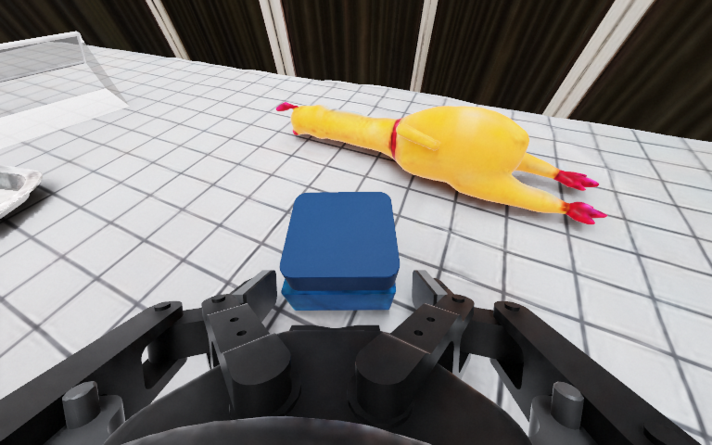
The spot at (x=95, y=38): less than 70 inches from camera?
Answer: Yes.
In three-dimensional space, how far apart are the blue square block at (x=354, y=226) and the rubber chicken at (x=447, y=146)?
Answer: About 4.5 inches.
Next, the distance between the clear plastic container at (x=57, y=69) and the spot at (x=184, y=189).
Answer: About 14.6 inches.
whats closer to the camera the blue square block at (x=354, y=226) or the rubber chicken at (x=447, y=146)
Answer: The blue square block.
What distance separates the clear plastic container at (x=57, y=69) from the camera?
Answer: About 13.5 inches.
